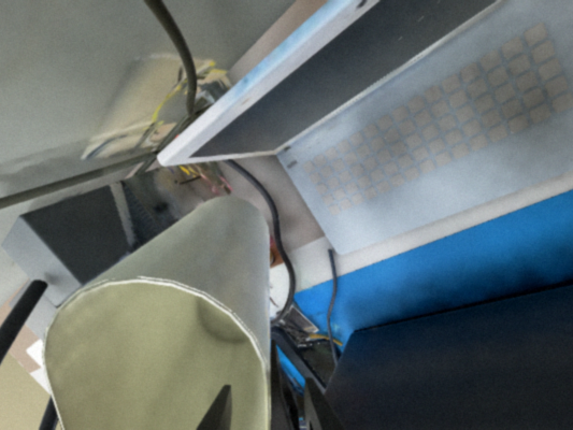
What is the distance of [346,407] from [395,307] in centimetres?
19.6

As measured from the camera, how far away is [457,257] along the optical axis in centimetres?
40.4

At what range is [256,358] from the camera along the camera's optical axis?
23.1 centimetres

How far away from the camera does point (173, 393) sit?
0.188 m

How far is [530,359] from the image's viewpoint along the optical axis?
0.278 m

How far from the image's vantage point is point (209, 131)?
0.190 metres

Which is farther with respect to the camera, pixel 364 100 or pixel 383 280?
pixel 383 280

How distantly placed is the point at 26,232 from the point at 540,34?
1.831 ft

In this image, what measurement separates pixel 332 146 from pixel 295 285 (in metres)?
0.258

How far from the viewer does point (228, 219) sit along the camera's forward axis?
158 millimetres

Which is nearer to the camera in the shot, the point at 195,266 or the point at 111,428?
the point at 195,266

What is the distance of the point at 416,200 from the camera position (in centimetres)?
37.7

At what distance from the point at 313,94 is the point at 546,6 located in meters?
0.247

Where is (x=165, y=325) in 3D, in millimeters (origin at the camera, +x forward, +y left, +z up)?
(183, 86, -77)

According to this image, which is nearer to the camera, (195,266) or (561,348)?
(195,266)

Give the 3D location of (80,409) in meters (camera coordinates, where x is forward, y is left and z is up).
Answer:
(0.107, 0.087, -0.082)

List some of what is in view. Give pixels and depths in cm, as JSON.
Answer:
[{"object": "dark rectangular slab", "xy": [324, 361], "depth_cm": 55.0}, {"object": "blue mat", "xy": [519, 252], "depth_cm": 37.9}]

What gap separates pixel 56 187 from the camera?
265 millimetres
